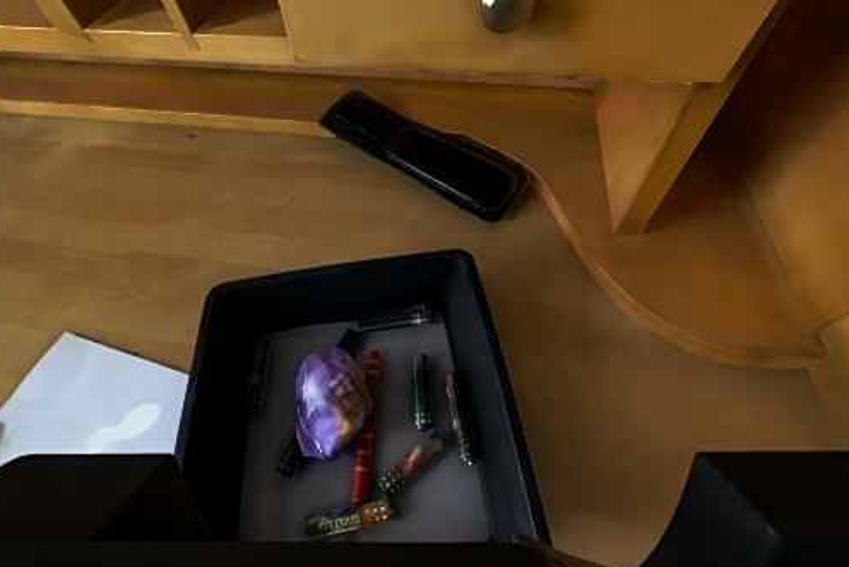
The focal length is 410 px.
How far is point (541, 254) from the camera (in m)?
0.322
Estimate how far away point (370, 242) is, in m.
0.338
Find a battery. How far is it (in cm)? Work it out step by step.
Pixel: (367, 322)
Opposite edges: (357, 324), (429, 313)
Span in pixels = √((429 − 357)² + (324 − 313)²) = 73 px
True span ≈ 4.9 cm
Distance from the camera = focal length × true span ÷ span in pixels = 410 × 4.9 ÷ 73 = 27.5 cm
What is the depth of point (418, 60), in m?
0.202
